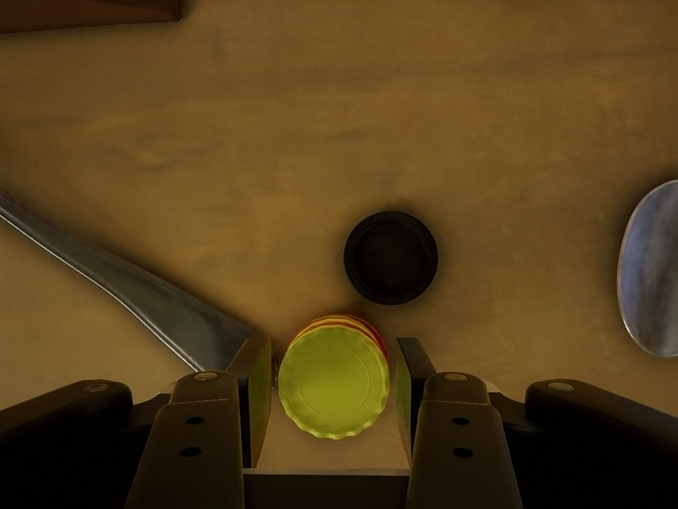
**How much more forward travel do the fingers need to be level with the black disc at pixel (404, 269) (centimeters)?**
3.3cm

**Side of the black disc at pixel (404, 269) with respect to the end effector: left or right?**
right

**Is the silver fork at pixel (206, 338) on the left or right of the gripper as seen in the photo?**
left

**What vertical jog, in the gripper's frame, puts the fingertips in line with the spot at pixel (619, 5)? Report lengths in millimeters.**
up: 116mm

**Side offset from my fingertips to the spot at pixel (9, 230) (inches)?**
left: 4.5in

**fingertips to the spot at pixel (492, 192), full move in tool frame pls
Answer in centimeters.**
right: 5.5cm, up: 5.2cm and forward: 3.8cm

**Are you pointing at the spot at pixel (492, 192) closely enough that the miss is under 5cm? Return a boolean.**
false

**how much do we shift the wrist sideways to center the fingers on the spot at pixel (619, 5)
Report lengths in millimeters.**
right: 98mm

